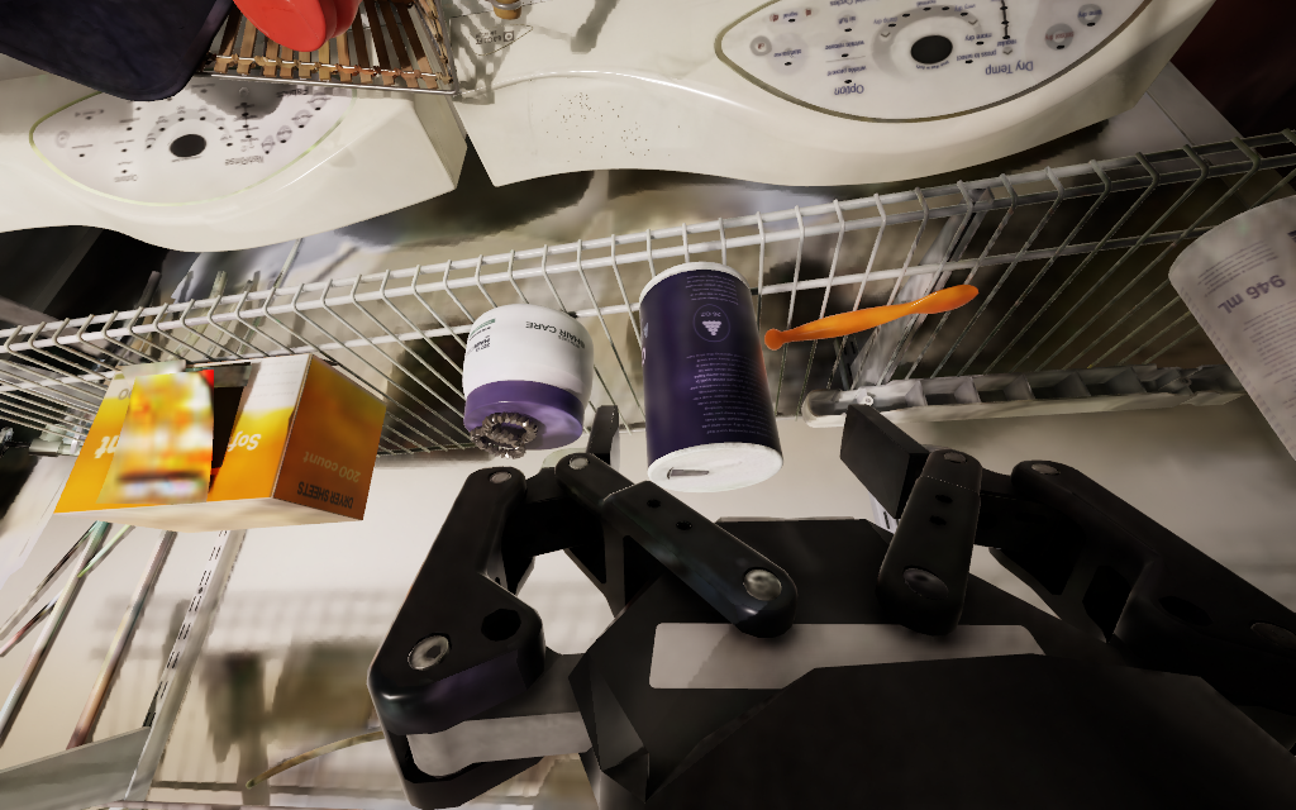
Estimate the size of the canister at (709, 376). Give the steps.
True size ~ 15.6 cm
Opposite edges: (704, 262), (716, 491)
Size in the image = sqrt((716 - 704)**2 + (491 - 262)**2) = 229 px
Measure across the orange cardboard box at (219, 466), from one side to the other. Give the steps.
True size ~ 15.6 cm
Opposite edges: (215, 362), (223, 530)
Size in the image = sqrt((223 - 215)**2 + (530 - 362)**2) = 168 px
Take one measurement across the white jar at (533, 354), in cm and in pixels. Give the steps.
True size ~ 9.6 cm
Opposite edges: (466, 348), (593, 360)
Size in the image = sqrt((593 - 466)**2 + (360 - 348)**2) = 128 px
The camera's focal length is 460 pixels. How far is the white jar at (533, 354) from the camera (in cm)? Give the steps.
Depth = focal length * true size / size in the image = 460 * 9.6 / 128 = 34.5 cm
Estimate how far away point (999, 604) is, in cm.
7.8
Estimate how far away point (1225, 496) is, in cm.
46.7
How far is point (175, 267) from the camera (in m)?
1.00
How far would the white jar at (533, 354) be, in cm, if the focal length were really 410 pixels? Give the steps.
Depth = focal length * true size / size in the image = 410 * 9.6 / 128 = 30.8 cm
